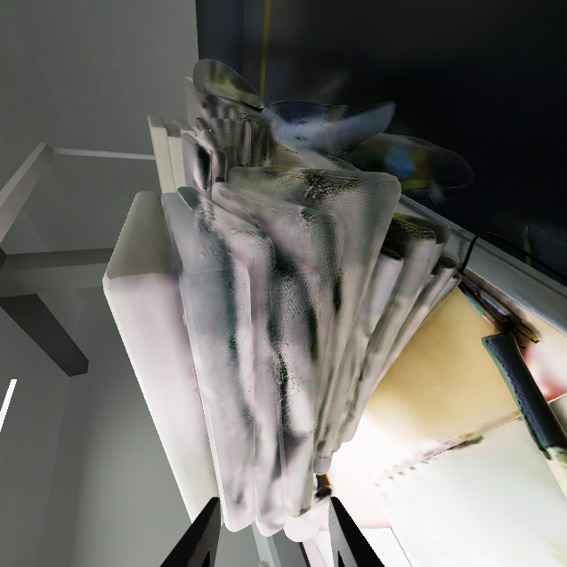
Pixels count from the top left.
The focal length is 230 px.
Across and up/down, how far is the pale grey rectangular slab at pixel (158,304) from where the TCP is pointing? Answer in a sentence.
In the wrist camera view, aligning the jaws with the pale grey rectangular slab at pixel (158,304) takes a move of 65 mm left and 77 mm up.
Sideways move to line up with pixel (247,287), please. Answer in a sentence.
Laterally, pixel (247,287) lies away from the gripper tips by 18 mm left.
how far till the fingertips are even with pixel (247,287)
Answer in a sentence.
The remaining forward travel before the fingers are even with pixel (247,287) is 65 mm.
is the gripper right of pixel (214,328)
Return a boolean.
true
